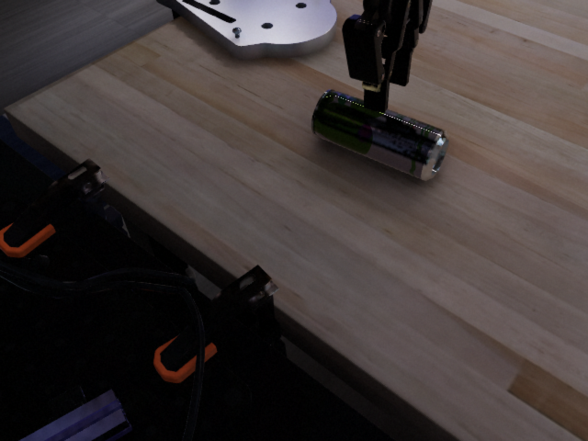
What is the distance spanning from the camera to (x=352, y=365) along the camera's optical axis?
1.397 feet

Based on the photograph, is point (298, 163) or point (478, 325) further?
point (298, 163)

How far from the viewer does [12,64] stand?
200.1 cm

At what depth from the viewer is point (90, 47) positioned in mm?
2072

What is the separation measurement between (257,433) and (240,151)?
311mm

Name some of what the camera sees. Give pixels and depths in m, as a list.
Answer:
- slim drink can (401, 132): 0.526 m

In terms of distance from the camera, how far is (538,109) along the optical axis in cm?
62.6

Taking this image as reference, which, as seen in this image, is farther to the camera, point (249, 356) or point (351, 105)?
point (351, 105)

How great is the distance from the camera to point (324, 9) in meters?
0.739

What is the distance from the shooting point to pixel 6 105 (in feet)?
6.045

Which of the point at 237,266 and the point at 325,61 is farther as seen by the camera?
the point at 325,61

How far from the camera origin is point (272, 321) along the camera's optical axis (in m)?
0.449

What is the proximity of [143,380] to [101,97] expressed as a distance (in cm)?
39.7

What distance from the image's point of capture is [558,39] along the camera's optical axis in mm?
723

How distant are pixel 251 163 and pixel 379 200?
141 millimetres

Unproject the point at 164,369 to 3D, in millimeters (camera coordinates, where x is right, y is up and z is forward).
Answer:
(-89, -103, 373)

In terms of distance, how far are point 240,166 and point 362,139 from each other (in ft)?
0.427

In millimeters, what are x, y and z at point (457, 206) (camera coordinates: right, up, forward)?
(159, 14, 530)
